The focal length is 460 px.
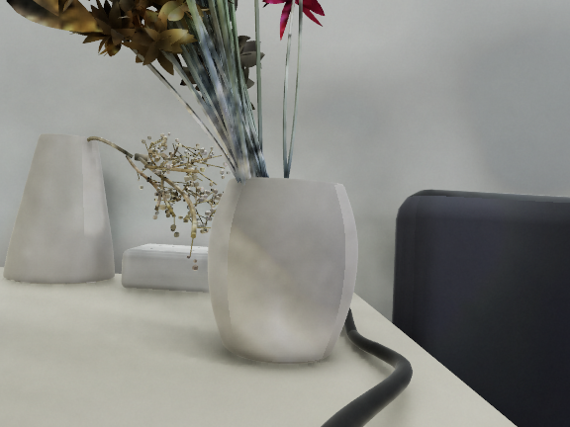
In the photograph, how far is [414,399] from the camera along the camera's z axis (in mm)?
171

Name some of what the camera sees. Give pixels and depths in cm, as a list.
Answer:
- white vase (256, 269): 18.9 cm
- beige dried twig (192, 213): 28.7 cm
- colourful dried flower bouquet (159, 36): 17.9 cm

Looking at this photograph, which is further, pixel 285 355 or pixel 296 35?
pixel 296 35

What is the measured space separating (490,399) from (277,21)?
1.239 feet

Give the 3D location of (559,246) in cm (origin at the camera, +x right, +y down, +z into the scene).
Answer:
(20.5, 2.5, 35.7)

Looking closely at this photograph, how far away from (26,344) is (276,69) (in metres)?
0.34

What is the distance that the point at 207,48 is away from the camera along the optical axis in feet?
0.58

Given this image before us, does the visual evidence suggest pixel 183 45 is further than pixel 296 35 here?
No

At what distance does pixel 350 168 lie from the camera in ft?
1.49

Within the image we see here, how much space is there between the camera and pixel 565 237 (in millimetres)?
358

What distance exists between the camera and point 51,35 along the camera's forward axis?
438 mm

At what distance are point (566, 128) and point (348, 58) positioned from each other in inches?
8.78

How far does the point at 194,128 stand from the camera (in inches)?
17.56

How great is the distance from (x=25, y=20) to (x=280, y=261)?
0.42 meters

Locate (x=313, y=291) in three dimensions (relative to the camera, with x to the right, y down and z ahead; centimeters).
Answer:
(1.1, 3.2, 19.1)

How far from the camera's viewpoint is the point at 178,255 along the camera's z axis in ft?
1.16

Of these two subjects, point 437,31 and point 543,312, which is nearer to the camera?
point 543,312

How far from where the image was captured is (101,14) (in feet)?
0.58
